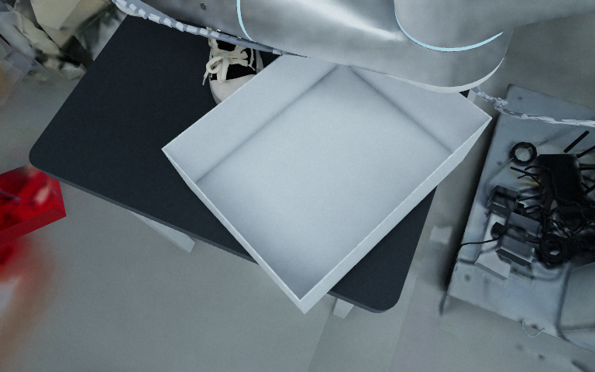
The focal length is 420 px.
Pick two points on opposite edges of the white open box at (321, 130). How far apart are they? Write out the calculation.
True size ≈ 30.7 cm
Edges: (264, 68), (401, 219)
Size in the image = √((401 - 264)² + (219 - 68)²) = 204 px
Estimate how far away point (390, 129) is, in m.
0.74
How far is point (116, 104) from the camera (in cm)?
79.3
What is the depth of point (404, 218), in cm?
68.5
